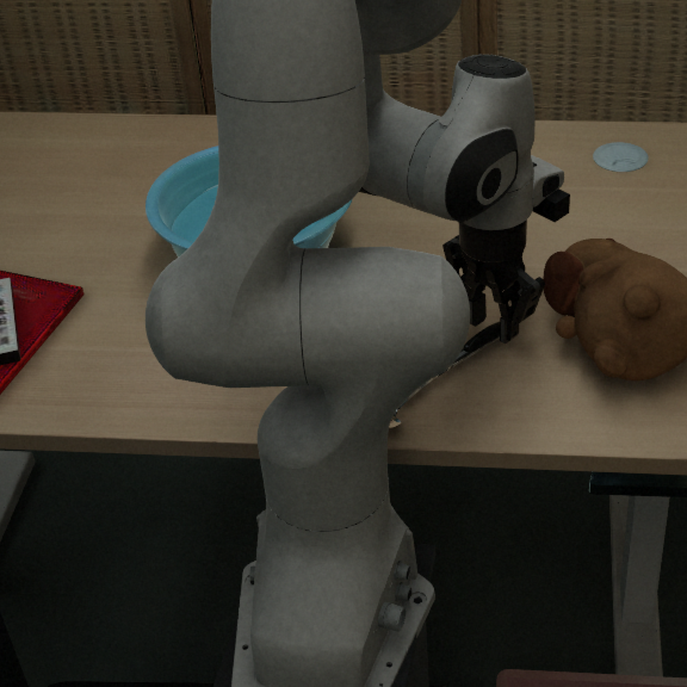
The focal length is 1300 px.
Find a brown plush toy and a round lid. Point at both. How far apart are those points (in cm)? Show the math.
Brown plush toy: pixel (637, 342), depth ≈ 140.5 cm
Round lid: pixel (616, 156), depth ≈ 183.6 cm
Difference in the image plane ≈ 26.5 cm
Depth difference = 183.6 − 140.5 = 43.1 cm
Straight-line distance = √(difference in the image plane² + depth difference²) = √(26.5² + 43.1²) = 50.6 cm
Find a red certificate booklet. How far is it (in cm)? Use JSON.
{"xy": [36, 323], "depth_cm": 157.3}
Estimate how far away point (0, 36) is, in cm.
226.6
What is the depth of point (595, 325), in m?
1.424
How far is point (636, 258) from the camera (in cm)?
145.5
